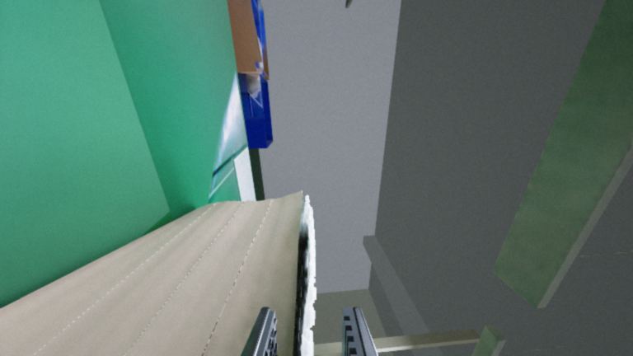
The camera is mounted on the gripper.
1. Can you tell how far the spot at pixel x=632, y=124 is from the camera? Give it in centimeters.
31.5 centimeters
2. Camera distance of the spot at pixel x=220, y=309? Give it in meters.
0.151 meters
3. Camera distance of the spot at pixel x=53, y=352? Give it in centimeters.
12.5 centimeters
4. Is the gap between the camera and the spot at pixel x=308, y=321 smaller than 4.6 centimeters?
Nope
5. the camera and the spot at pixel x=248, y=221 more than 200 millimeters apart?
Yep
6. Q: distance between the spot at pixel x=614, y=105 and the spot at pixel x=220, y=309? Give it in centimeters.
64.7 centimeters
